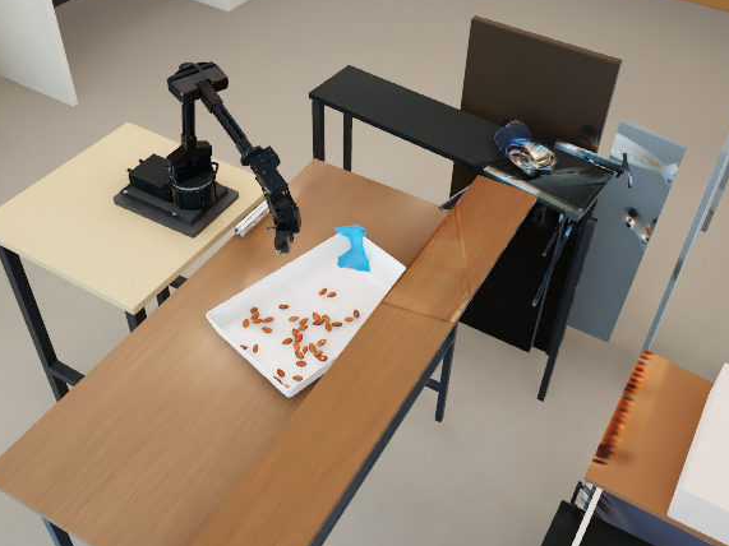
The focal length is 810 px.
the depth at the white tray @ (344, 264) in centimeters? Leave out the unit.
=> 167
What is the depth value of the spot at (467, 255) in centimeters? Leave out the unit.
=> 154
Which sits further from the lens, the spot at (504, 190) or the spot at (124, 456)?
=> spot at (504, 190)
Compute the depth of the spot at (432, 354) in camera coordinates. Give it in centimeters. Leave out the unit.
=> 136
What's the depth to the spot at (374, 197) in centimeters? Leave out the unit.
=> 184
I want to know how far the spot at (289, 334) is from the camera. Give it in centimeters. Leave out the unit.
=> 154
depth from camera for the spot at (447, 364)
Give it in centimeters. Leave out the unit.
=> 212
